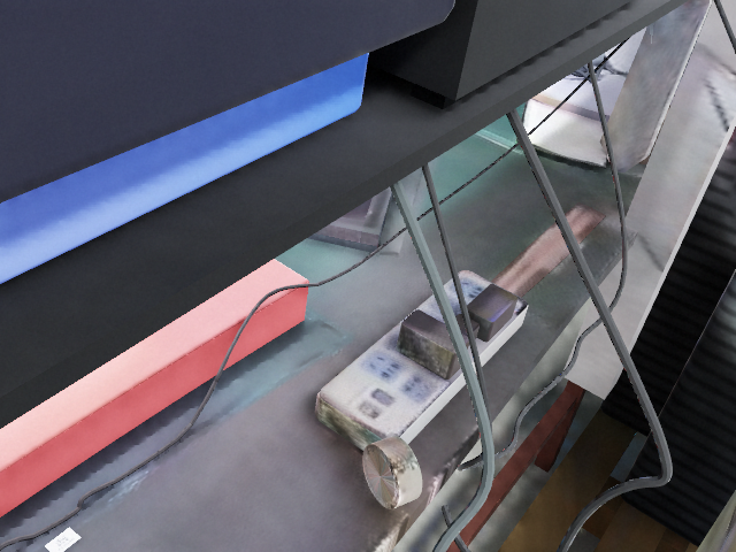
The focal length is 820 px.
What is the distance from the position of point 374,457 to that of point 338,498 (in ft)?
0.164

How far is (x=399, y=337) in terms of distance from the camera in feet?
2.674

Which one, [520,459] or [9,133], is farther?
[520,459]

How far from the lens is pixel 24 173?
21.6 centimetres

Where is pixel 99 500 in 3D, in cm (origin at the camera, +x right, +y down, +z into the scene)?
(-22.1, 18.5, 67.7)

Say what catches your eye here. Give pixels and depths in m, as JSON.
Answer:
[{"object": "white power strip", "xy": [365, 419], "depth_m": 0.748}, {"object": "hanging wire", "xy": [592, 506], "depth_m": 0.561}, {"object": "thin cord", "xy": [197, 414], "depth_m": 0.748}]

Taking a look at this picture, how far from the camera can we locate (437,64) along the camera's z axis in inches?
15.87

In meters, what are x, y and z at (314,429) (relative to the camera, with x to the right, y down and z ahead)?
(-0.050, 0.144, 0.772)

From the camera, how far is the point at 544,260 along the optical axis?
3.451 feet

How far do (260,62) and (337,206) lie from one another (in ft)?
0.281

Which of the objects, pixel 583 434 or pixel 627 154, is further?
pixel 583 434

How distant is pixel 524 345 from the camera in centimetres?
91.4

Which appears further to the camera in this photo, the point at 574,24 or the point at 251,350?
the point at 251,350

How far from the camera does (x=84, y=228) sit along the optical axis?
287 mm

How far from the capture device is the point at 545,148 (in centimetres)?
128.3

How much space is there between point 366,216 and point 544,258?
237 mm

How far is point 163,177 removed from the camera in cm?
30.9

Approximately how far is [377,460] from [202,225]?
431mm
